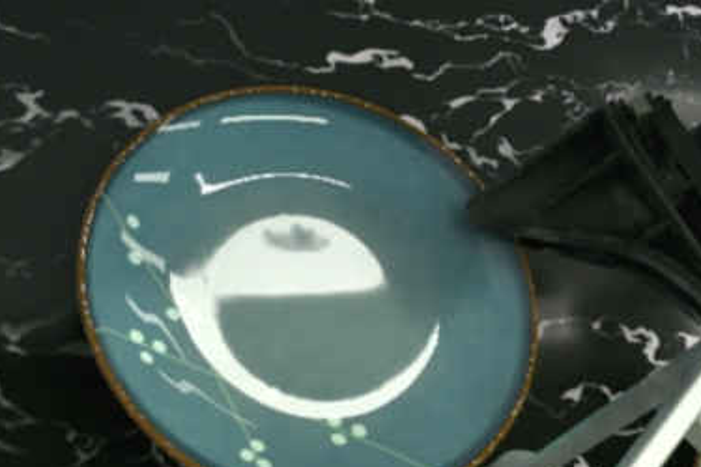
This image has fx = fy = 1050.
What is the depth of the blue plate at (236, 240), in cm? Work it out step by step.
Physical span ~ 21.5 cm
Opposite edges: (93, 194), (521, 408)
Apparent span = sqrt((521 - 93)**2 + (408 - 194)**2) = 479 px
Distance = focal length * physical span / apparent span = 1050 * 21.5 / 479 = 47.1 cm
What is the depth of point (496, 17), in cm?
64.9
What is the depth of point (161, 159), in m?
0.48
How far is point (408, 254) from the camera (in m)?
0.52
